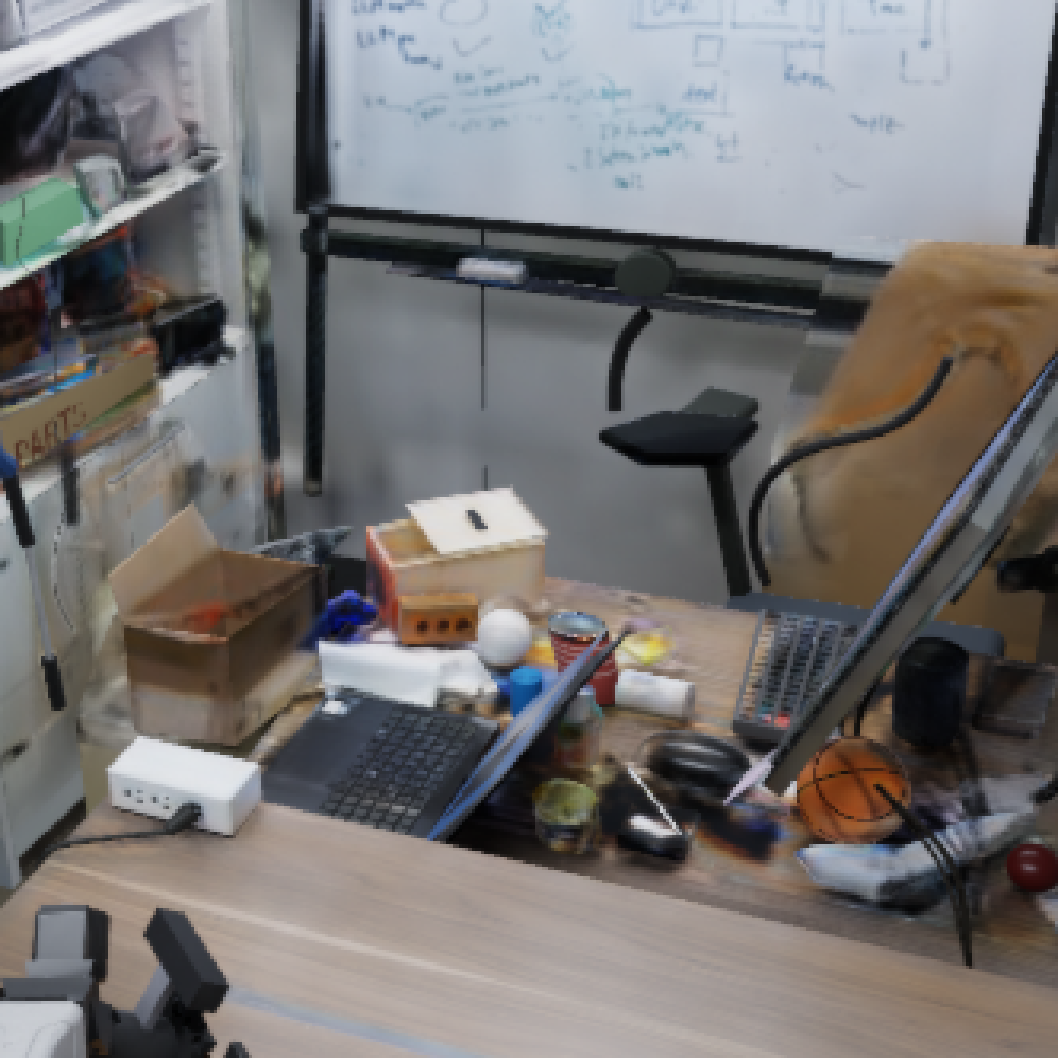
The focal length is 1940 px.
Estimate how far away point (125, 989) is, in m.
1.724
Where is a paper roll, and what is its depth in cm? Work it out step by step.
Position in the image: (632, 693)
Opposite edges: (615, 689), (694, 704)
Size in the image = √((694 − 615)² + (704 − 689)²) = 80 px
Real size ≈ 9.2 cm
Distance = focal length × real size / size in the image = 1940 × 9.2 / 80 = 223.1 cm
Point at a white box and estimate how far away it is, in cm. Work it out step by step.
Position in the image: (160, 788)
Opposite edges: (111, 768), (258, 804)
Size in the image = √((258 − 111)² + (804 − 768)²) = 151 px
Real size ≈ 15.1 cm
Distance = focal length × real size / size in the image = 1940 × 15.1 / 151 = 194.0 cm
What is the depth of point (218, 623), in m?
2.554
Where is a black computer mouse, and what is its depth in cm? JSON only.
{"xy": [667, 747], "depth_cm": 218.4}
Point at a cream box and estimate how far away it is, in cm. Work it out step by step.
Position in the image: (466, 543)
Opposite edges: (366, 574), (544, 543)
Size in the image = √((544 − 366)² + (574 − 543)²) = 181 px
Real size ≈ 23.6 cm
Distance = focal length × real size / size in the image = 1940 × 23.6 / 181 = 253.0 cm
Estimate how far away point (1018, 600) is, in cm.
306.3
